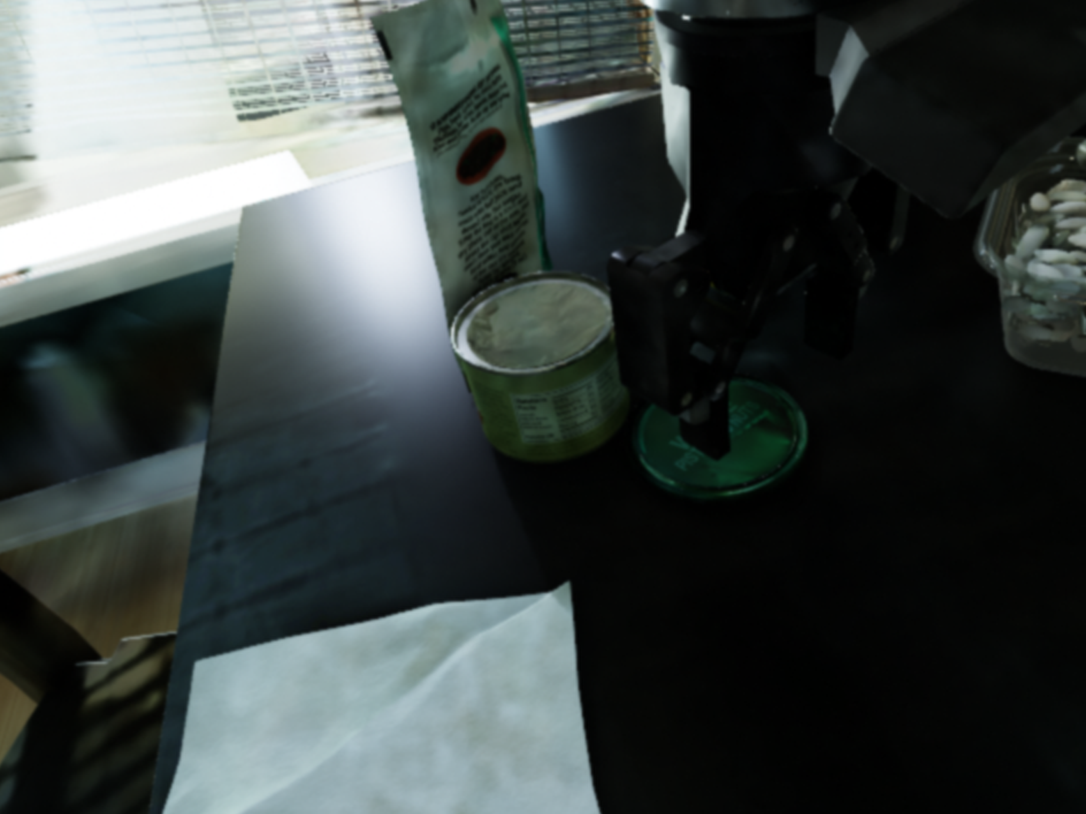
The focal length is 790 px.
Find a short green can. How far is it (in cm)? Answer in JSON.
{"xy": [554, 393], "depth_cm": 37.6}
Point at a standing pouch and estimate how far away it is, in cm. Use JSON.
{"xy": [467, 89], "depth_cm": 37.0}
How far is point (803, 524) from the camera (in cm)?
35.1
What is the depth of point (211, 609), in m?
0.372
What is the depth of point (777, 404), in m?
0.403
